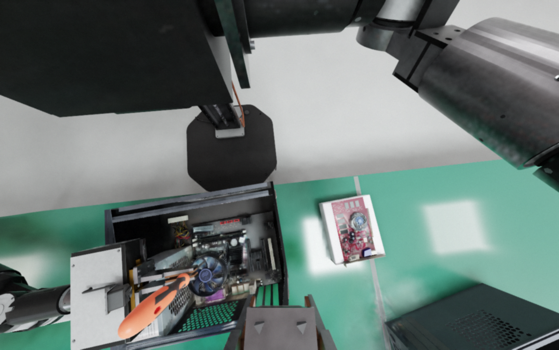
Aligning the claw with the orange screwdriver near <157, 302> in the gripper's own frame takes 135 mm to the left and 18 mm down.
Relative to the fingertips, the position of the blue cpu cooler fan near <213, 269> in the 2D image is higher.
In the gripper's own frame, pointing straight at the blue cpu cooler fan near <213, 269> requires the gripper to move down.
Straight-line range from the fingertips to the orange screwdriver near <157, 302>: 140 mm.
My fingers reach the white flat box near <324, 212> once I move 131 mm to the right, 46 mm up and 330 mm forward.
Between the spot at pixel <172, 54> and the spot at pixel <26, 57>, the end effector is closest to the spot at pixel <172, 54>.
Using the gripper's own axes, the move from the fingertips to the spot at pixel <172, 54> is 138 mm to the left, 278 mm up and 31 mm forward.
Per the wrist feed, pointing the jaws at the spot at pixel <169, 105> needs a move up.
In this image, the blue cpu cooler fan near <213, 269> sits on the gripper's left.
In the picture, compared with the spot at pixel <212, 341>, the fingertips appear higher.
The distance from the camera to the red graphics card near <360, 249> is 470 mm.
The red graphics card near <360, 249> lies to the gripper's right.
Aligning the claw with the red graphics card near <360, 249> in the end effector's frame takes 227 mm to the right and 54 mm down.
